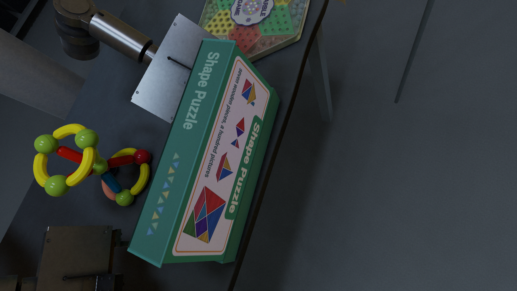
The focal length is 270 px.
**Question:** Need the closer of the yellow curved stick @ x=89, y=162 and the green puzzle box @ x=215, y=150 to the camera. Tell me briefly.
**Answer:** Looks like the green puzzle box.

**Question:** Ranking the straight stick @ x=112, y=185 and the green ball @ x=59, y=188 by distance from the camera, which comes out farther? Answer in a sentence.
**Answer:** The straight stick is more distant.

**Question:** Estimate the physical length of the green puzzle box @ x=215, y=150 from the picture. Answer in a sentence.
**Answer:** It's about 29.6 centimeters long.

